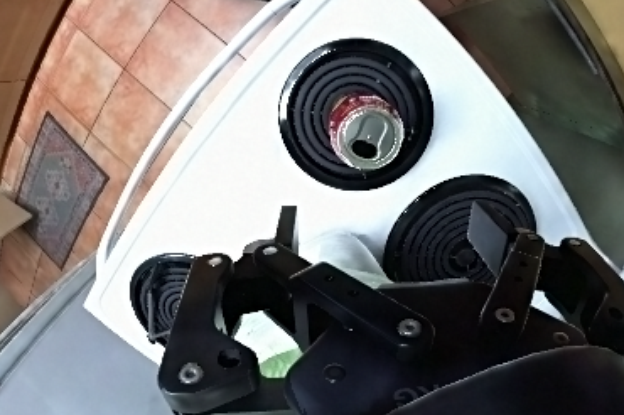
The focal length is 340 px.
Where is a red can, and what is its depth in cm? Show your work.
Position in the image: (378, 132)
Opposite edges: (328, 129), (402, 129)
Span in pixels = 402 - 328 = 74 px
Actual span ≈ 6.4 cm
Distance = focal length × actual span / span in pixels = 340 × 6.4 / 74 = 29.4 cm
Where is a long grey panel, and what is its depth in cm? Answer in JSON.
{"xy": [9, 360], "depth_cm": 49.0}
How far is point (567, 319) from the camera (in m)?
0.10
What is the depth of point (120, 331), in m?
0.57
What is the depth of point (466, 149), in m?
0.41
